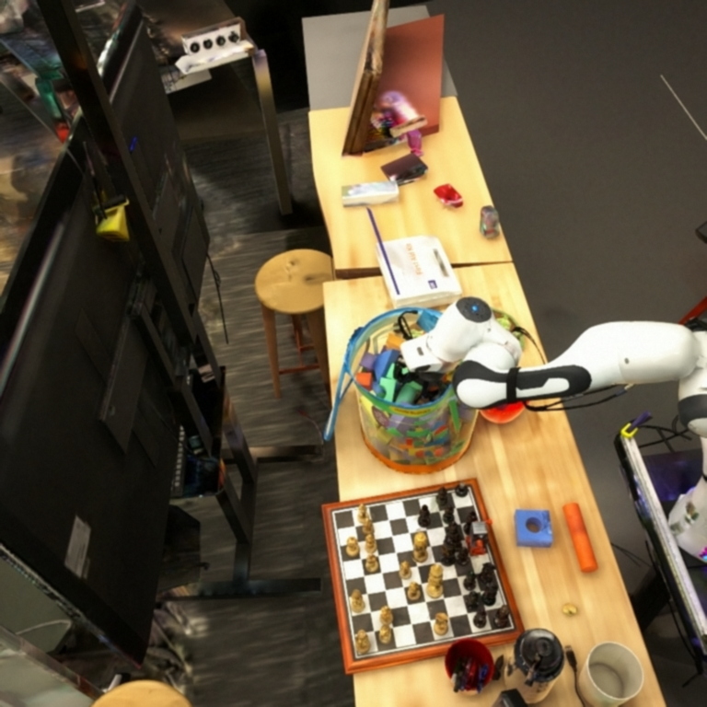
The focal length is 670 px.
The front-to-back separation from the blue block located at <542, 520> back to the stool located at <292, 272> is 108 cm.
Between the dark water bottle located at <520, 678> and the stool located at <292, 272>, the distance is 172 cm.
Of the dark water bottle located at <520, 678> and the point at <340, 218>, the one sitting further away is the point at <340, 218>.
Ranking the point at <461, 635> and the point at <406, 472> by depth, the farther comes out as the point at <406, 472>.
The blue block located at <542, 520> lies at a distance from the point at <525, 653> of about 39 cm.
